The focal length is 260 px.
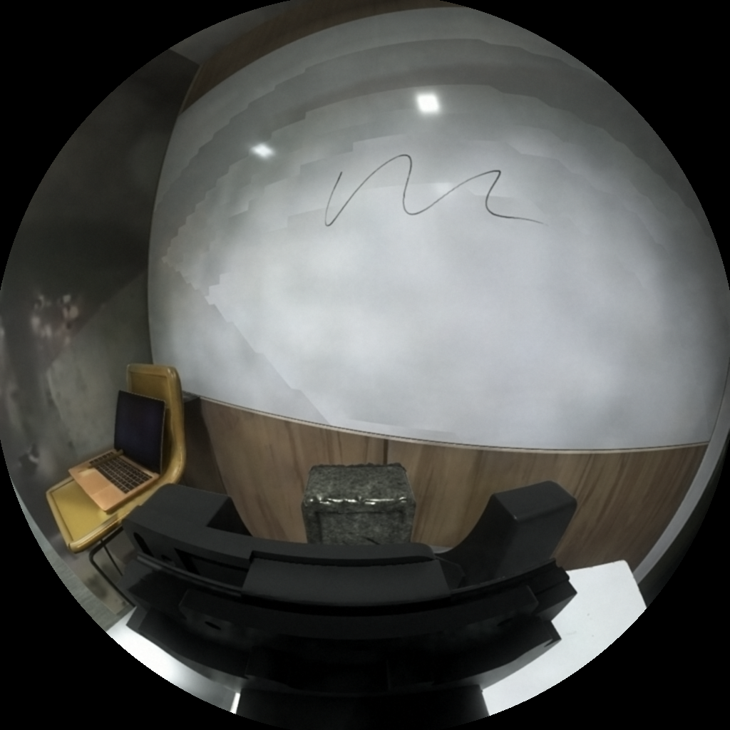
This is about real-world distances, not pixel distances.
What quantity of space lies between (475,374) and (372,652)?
1.420 feet

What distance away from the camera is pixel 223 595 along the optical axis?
2.5 centimetres

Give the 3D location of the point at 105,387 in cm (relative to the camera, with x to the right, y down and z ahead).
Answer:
(-92.6, 8.0, 58.0)

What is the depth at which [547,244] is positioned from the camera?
317mm

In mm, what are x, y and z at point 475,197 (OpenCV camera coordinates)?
(187, -282, 341)

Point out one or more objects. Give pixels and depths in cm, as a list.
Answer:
- gold laptop [108,482]: 37.8 cm

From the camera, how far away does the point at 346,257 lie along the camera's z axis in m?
0.44

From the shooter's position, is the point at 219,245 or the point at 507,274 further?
the point at 219,245

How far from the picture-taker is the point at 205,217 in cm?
54.4

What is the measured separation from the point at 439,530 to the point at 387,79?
1048 mm

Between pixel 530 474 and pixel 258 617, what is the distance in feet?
1.80

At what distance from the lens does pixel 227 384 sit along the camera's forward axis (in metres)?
0.62

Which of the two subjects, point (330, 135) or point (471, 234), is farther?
point (330, 135)

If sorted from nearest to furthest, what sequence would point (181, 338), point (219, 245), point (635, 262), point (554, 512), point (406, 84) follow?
point (554, 512), point (635, 262), point (406, 84), point (219, 245), point (181, 338)

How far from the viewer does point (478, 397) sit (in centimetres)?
41.4

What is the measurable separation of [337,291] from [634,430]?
677 mm

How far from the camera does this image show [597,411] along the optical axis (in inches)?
13.15

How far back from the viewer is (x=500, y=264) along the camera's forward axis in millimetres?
356
